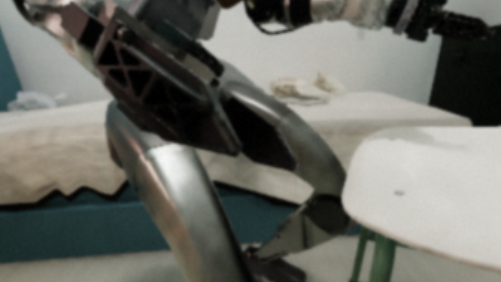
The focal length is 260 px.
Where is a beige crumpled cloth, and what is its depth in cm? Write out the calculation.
Location: (284, 88)
Edge pixels: (270, 85), (344, 85)
Size in the image = 344 − 270 = 74 px
Actual size ≈ 34.1 cm
Distance from the camera = focal length × actual size / size in the image = 260 × 34.1 / 74 = 119.8 cm
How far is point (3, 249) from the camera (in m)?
0.84
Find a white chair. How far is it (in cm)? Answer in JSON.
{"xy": [442, 199], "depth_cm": 26.9}
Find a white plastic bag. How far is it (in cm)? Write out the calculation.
Location: (26, 102)
Edge pixels: (14, 100), (62, 100)
Size in the image = 62 − 14 = 48 px
Actual size ≈ 23.4 cm
Distance from the camera = focal length × actual size / size in the image = 260 × 23.4 / 48 = 126.8 cm
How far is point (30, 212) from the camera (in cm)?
80.2
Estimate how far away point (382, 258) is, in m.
0.25
